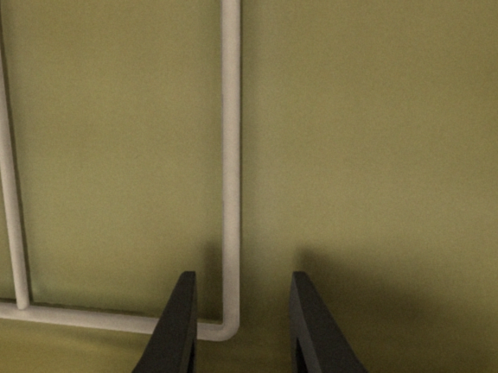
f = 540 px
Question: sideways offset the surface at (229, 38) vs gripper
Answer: Left by 0.4 centimetres.

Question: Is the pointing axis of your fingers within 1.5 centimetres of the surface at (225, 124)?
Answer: No.

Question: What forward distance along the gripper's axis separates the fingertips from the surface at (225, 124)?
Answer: About 2.5 centimetres.

